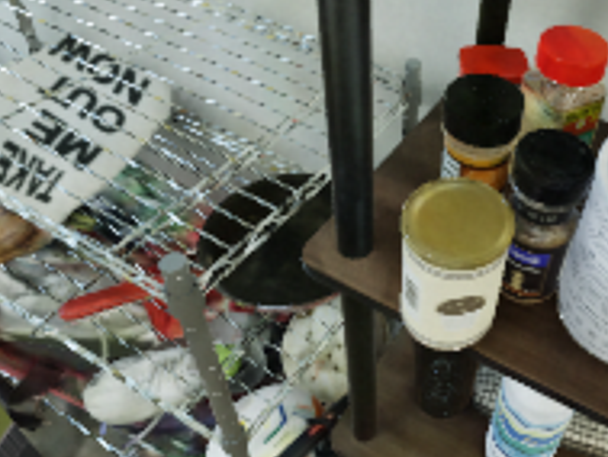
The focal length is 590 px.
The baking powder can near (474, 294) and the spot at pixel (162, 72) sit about 39.8 inches from each other.
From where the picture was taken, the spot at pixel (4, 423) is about 56.9 inches away.
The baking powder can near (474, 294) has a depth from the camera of 14.5 inches.
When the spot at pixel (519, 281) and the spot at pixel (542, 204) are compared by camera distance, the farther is the spot at pixel (519, 281).
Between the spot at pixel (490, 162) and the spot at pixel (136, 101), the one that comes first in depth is the spot at pixel (490, 162).
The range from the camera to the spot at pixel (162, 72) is 49.2 inches.
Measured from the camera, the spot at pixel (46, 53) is 52.1 inches away.
